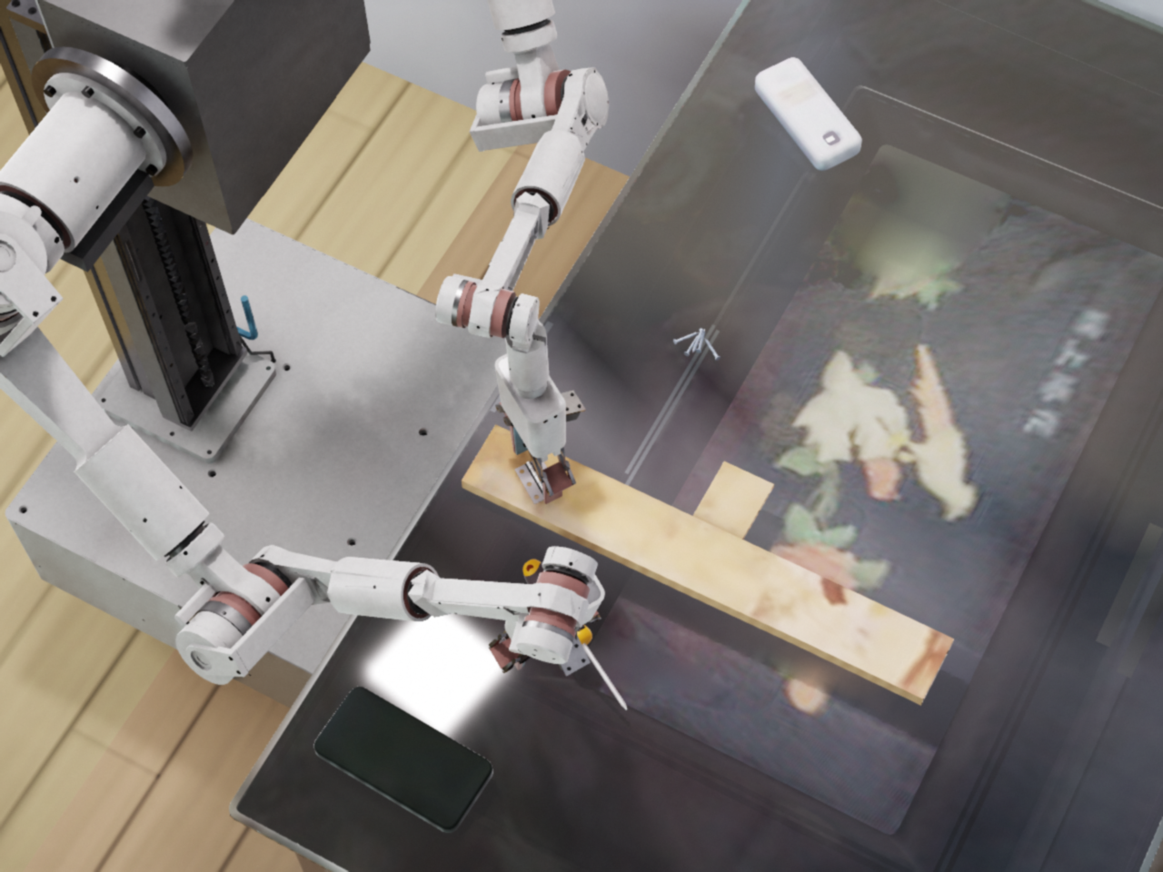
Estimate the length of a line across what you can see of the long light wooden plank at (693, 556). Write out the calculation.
Actual size ~ 55.2 cm
Opposite edges: (477, 454), (937, 672)
Apparent size = sqrt((937 - 477)**2 + (672 - 454)**2) = 509 px
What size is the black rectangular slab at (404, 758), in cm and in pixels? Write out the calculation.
Actual size ~ 17.6 cm
Opposite edges: (332, 715), (475, 801)
Apparent size = sqrt((475 - 332)**2 + (801 - 715)**2) = 167 px
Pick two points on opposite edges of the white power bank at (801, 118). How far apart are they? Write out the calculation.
Actual size ~ 6.6 cm
Opposite edges: (786, 130), (829, 97)
Apparent size = sqrt((829 - 786)**2 + (130 - 97)**2) = 54 px
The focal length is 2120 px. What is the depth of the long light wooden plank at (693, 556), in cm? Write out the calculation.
Distance = focal length * actual size / apparent size = 2120 * 55.2 / 509 = 229.9 cm
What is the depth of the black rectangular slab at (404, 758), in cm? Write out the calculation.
Distance = focal length * actual size / apparent size = 2120 * 17.6 / 167 = 223.4 cm
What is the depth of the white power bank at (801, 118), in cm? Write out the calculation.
Distance = focal length * actual size / apparent size = 2120 * 6.6 / 54 = 259.1 cm
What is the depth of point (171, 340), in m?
2.76
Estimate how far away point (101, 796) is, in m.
3.06
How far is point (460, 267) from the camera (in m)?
3.48
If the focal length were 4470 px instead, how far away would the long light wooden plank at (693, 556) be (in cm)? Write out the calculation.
Distance = focal length * actual size / apparent size = 4470 * 55.2 / 509 = 484.8 cm
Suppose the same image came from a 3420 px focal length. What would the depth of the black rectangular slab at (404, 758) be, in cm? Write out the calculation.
Distance = focal length * actual size / apparent size = 3420 * 17.6 / 167 = 360.4 cm
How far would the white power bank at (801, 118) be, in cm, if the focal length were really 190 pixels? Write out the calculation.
Distance = focal length * actual size / apparent size = 190 * 6.6 / 54 = 23.2 cm
